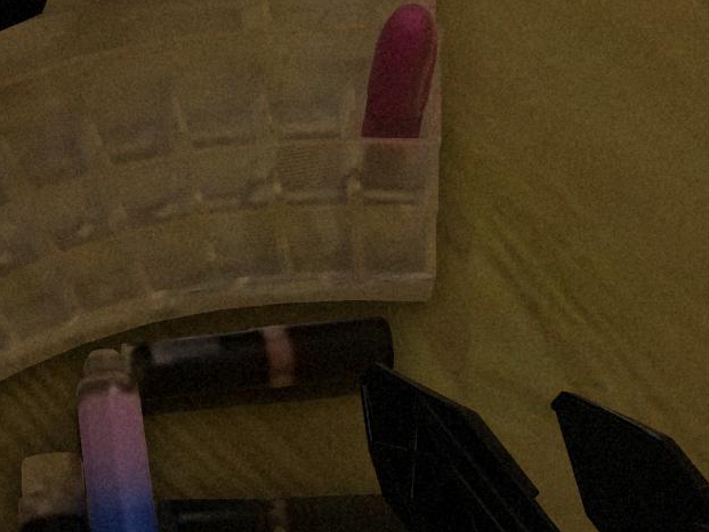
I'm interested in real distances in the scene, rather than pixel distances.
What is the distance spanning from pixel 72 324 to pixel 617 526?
0.221 m

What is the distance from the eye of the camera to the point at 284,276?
1001mm

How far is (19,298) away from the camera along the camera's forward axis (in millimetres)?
997

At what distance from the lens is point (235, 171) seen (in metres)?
1.019

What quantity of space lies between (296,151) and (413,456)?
277 millimetres

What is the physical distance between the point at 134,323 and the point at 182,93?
0.078 metres

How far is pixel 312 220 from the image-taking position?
39.84 inches

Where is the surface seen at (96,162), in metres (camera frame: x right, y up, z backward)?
(-0.079, 0.032, -1.011)

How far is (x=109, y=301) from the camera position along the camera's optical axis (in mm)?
1004

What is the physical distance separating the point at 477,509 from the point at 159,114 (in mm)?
331

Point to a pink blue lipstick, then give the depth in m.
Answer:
[127,457], 0.960 m

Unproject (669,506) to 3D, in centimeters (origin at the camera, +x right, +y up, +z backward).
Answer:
(7.8, -6.0, -82.1)

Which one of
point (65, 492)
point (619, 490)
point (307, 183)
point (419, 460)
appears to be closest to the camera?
point (419, 460)

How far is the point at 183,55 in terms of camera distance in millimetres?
1013

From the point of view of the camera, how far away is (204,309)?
3.303ft

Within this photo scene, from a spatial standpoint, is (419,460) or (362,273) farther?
(362,273)

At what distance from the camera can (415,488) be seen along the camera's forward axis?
0.748m

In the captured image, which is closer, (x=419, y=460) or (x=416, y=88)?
(x=419, y=460)
